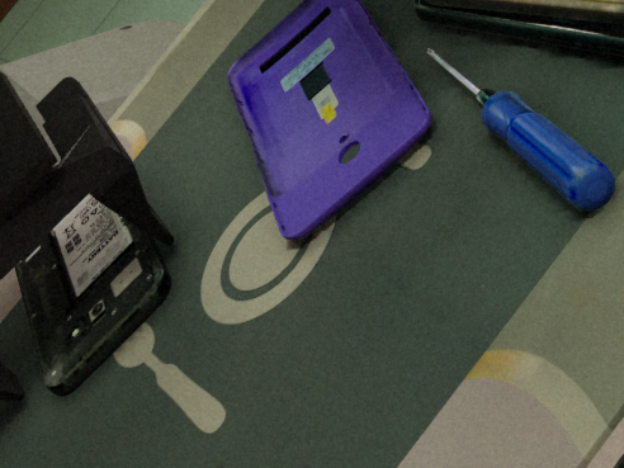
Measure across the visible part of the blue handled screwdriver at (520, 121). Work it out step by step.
Actual span ≈ 1.4 cm
Endpoints: (504, 141), (532, 109)
Span in pixels = √((532 - 504)² + (141 - 109)²) = 43 px
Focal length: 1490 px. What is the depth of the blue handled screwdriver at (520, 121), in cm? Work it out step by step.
Depth = focal length × actual span / span in pixels = 1490 × 1.4 / 43 = 48.5 cm
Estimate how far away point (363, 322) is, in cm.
51.7
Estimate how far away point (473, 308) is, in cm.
48.2
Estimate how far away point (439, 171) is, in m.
0.544
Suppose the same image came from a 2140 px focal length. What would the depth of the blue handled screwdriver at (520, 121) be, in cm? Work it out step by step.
Depth = focal length × actual span / span in pixels = 2140 × 1.4 / 43 = 69.7 cm
